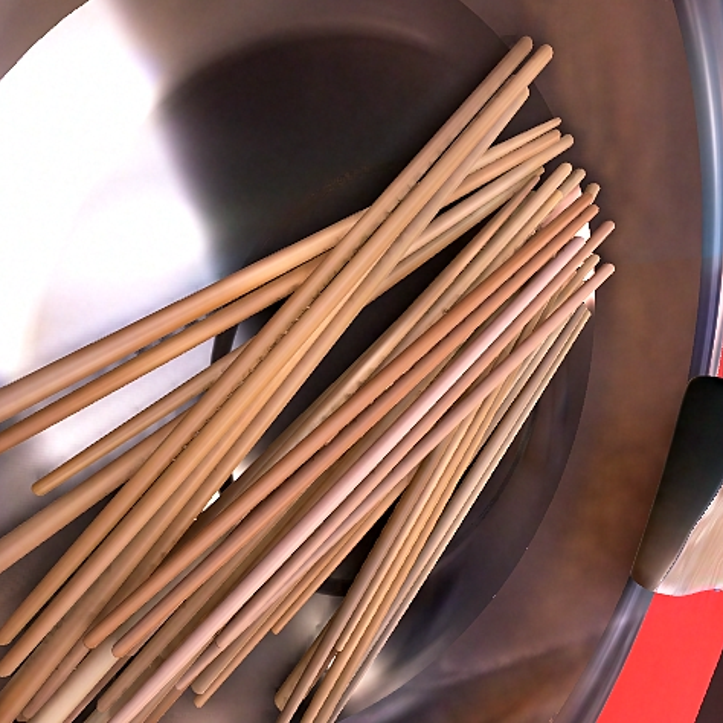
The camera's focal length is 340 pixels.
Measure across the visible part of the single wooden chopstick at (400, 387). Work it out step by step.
Real size ≈ 25.9 cm
Edges: (113, 655), (596, 206)
Size in the image = √((596 − 113)² + (655 − 206)²) = 659 px
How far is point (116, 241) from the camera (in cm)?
8.8
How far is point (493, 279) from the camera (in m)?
0.15
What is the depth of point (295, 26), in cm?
10.5
